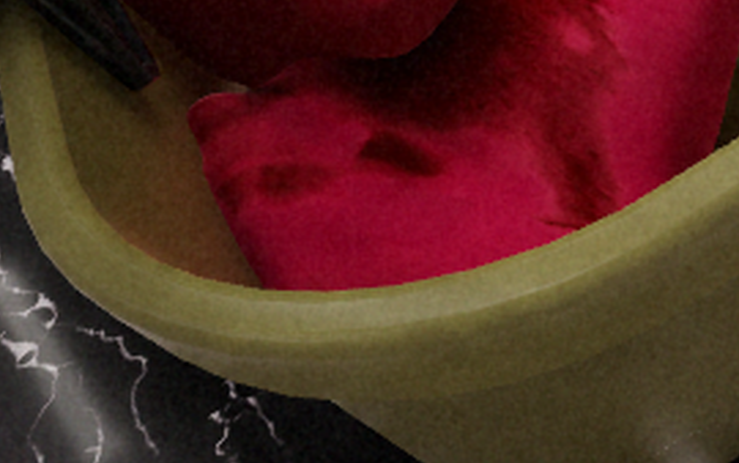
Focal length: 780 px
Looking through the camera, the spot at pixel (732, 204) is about 7.6cm away.
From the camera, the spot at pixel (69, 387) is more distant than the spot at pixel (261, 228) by 17.0cm.
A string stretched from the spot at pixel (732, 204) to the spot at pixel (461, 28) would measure 14.2cm.
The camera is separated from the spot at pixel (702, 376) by 13.1cm.
